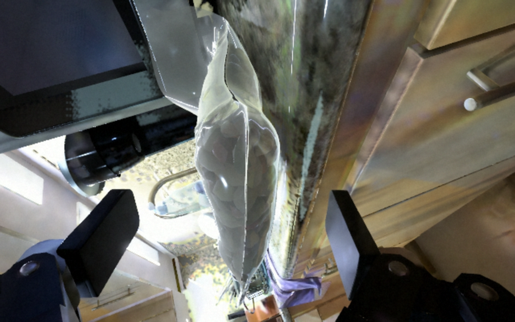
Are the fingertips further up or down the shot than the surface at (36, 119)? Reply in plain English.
In the shot, the fingertips appear further down.
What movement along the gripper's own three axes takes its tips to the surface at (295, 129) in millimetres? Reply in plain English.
Looks like 38 mm to the right, 9 mm up and 59 mm forward.
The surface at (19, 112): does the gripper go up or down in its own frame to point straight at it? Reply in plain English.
In the tool frame, pointing straight at the surface at (19, 112) requires the gripper to move down.
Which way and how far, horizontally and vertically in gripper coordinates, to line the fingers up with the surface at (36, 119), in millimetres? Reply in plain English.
Aligning the claw with the surface at (36, 119) in the tool frame takes 228 mm to the left and 21 mm down.
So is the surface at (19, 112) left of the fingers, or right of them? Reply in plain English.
left
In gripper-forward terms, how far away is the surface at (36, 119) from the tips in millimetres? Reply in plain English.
I'd say 171 mm.
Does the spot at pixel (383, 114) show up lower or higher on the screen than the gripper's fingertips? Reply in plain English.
The spot at pixel (383, 114) is higher in the shot.
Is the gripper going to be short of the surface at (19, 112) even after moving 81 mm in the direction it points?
yes
